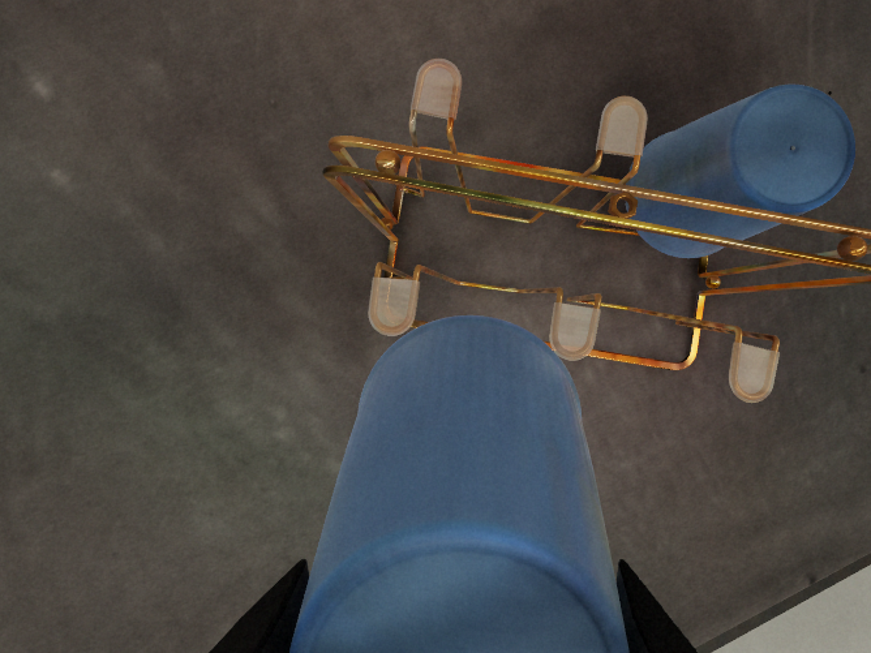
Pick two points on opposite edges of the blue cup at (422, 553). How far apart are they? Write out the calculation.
True span ≈ 5.3 cm
Edge pixels: (315, 553), (609, 553)
Apparent span = 609 − 315 = 294 px
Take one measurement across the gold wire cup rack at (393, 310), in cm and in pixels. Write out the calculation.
True span ≈ 11.5 cm
Edge pixels: (586, 355), (634, 98)
Apparent span = √((634 − 586)² + (355 − 98)²) = 261 px
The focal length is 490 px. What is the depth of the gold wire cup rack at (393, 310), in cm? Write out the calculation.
Distance from the camera = focal length × true span / apparent span = 490 × 11.5 / 261 = 21.6 cm
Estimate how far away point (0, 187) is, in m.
0.348
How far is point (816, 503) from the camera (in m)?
0.360
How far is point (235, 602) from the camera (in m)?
0.346
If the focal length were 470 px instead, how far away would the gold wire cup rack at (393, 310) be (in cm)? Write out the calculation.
Distance from the camera = focal length × true span / apparent span = 470 × 11.5 / 261 = 20.7 cm
